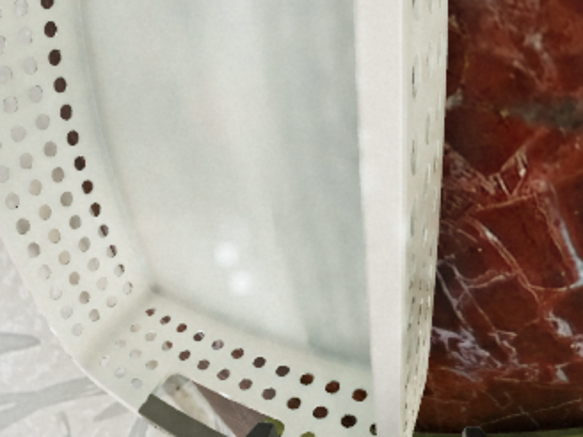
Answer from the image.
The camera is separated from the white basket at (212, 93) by 16cm.
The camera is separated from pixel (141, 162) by 21cm.
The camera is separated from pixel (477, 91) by 11cm.
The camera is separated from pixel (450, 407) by 20cm.
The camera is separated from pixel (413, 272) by 9cm.
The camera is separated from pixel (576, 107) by 10cm.
